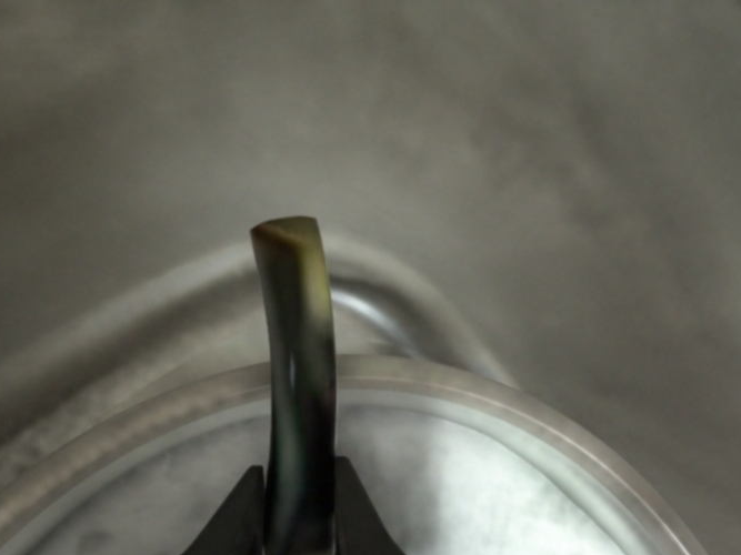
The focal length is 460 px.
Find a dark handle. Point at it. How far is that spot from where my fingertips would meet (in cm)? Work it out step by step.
Where the fingertips would meet: pixel (299, 479), depth: about 11.6 cm
Dark handle: pixel (297, 474), depth: about 10.7 cm
Ahead = object depth - fingertip depth = 10.7 - 11.6 = -0.9 cm
Right of the fingertips: about 0.0 cm
Down from the fingertips: about -0.4 cm
Total distance = sqrt(ahead^2 + right^2 + down^2) = sqrt((-0.9)^2 + 0.0^2 + (-0.4)^2) = 1.0 cm
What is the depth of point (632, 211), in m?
0.13
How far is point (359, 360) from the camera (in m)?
0.14
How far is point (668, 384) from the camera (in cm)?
15.7
